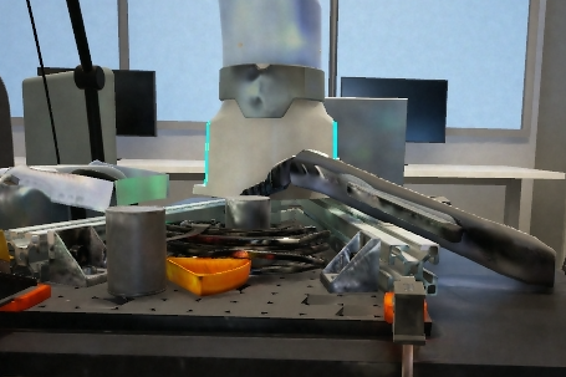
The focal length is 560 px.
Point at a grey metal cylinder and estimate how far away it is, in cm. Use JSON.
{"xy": [131, 232], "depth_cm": 40.3}
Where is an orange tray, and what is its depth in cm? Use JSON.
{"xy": [209, 276], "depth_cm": 41.3}
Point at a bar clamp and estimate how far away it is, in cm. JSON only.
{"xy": [407, 329], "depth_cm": 30.1}
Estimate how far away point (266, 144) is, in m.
0.59
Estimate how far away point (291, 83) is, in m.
0.59
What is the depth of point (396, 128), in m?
1.08
